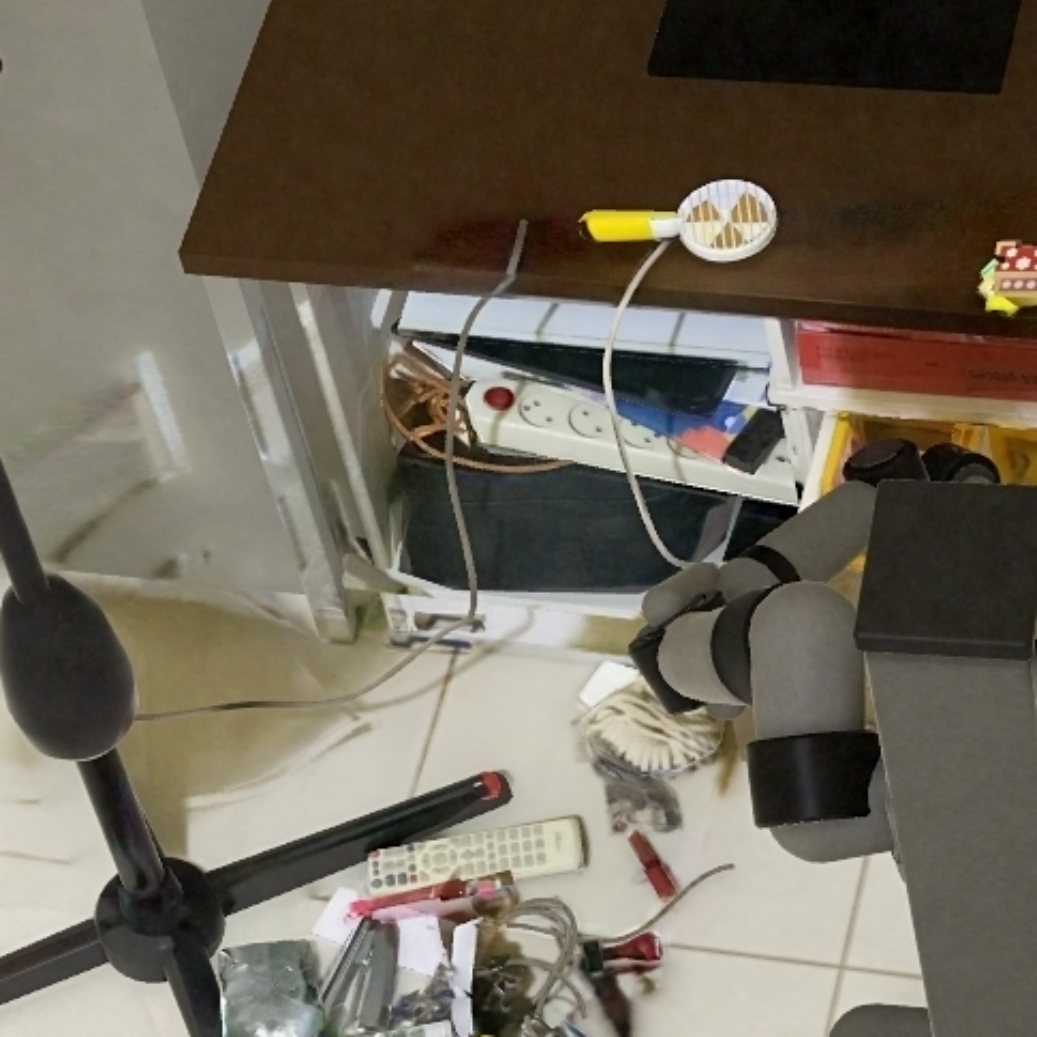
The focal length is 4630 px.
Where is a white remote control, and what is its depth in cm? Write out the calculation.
Position in the image: (548, 856)
Endpoints: (370, 875), (581, 842)
Span in pixels = √((581 − 370)² + (875 − 842)²) = 214 px
True span ≈ 19.7 cm
Depth = focal length × true span ÷ span in pixels = 4630 × 19.7 ÷ 214 = 426.2 cm
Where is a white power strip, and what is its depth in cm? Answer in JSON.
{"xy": [492, 411], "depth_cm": 425.5}
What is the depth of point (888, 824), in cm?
329.6
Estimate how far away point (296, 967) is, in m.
4.241
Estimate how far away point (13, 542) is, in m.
3.892
